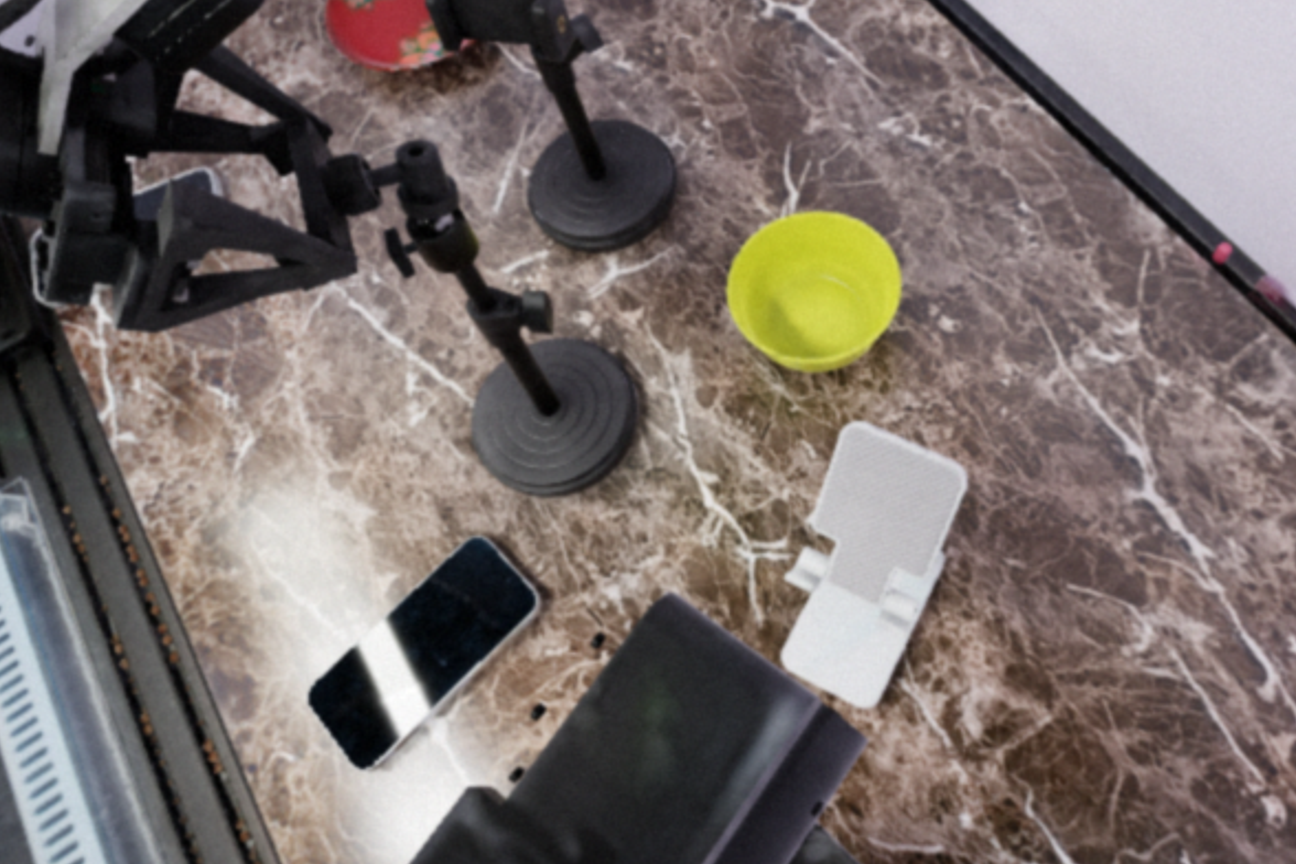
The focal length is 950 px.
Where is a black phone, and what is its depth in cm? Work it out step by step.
Pixel: (371, 693)
Edges: (332, 738), (515, 567)
Span in pixels = √((515 − 332)² + (738 − 567)²) = 250 px
True span ≈ 14.7 cm
Depth = focal length × true span ÷ span in pixels = 950 × 14.7 ÷ 250 = 55.9 cm
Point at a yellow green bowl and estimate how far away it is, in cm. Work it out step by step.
Pixel: (783, 287)
Edges: (757, 345), (873, 229)
Span in pixels = √((873 − 757)² + (345 − 229)²) = 164 px
True span ≈ 10.9 cm
Depth = focal length × true span ÷ span in pixels = 950 × 10.9 ÷ 164 = 63.1 cm
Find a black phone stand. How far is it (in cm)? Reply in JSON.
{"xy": [633, 195], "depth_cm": 69.7}
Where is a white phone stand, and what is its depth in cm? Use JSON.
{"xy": [893, 519], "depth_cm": 46.4}
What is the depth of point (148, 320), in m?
0.359
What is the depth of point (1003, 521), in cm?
59.6
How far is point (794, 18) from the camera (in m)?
0.769
